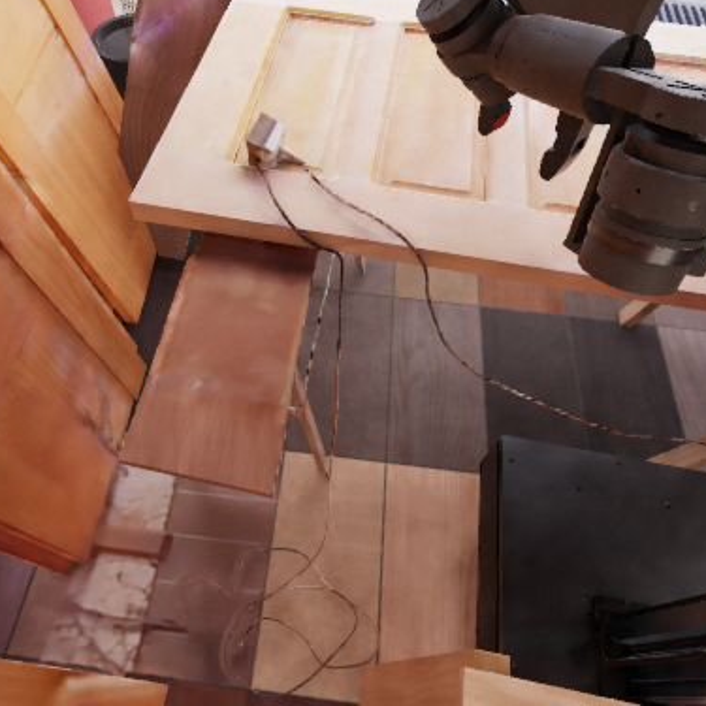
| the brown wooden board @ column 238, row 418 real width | 8.4 inches. |
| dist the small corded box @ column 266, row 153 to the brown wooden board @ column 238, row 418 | 18.8 inches. |
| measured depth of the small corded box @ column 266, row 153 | 38.8 inches. |
